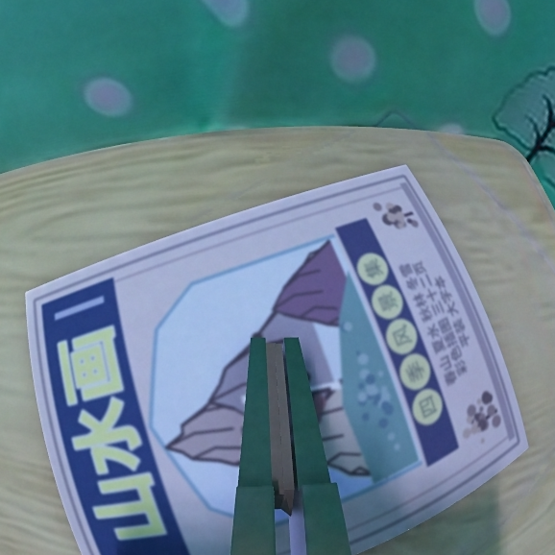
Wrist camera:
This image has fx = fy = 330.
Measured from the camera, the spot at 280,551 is 9.3 cm away.
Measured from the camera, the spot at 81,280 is 13.0 cm away.
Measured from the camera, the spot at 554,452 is 11.1 cm away.
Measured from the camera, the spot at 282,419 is 6.8 cm away.
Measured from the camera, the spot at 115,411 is 11.0 cm away.
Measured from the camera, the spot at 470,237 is 15.4 cm away.
